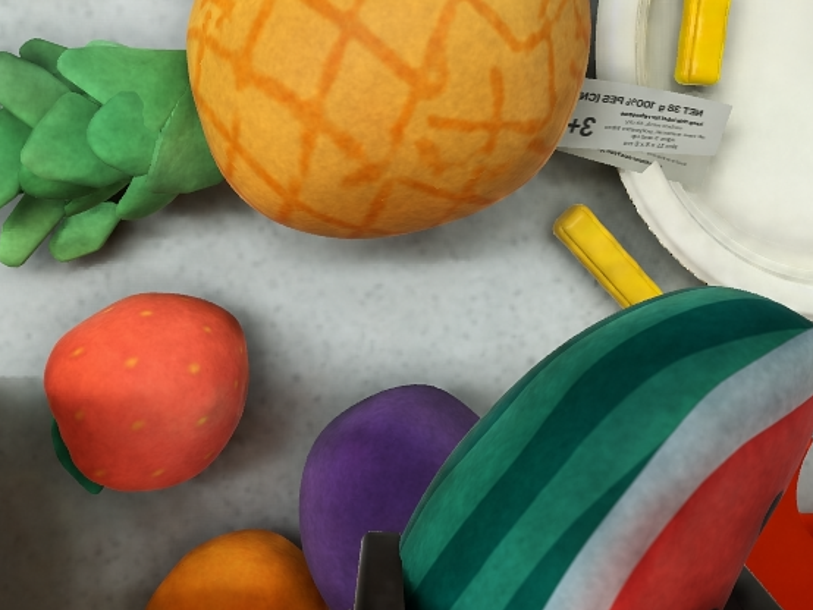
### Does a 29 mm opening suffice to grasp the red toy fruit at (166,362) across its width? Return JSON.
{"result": false}

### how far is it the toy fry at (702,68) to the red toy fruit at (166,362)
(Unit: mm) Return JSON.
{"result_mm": 180}

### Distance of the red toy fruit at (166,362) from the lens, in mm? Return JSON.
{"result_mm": 236}

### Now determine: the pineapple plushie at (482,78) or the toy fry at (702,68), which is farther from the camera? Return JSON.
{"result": "toy fry"}

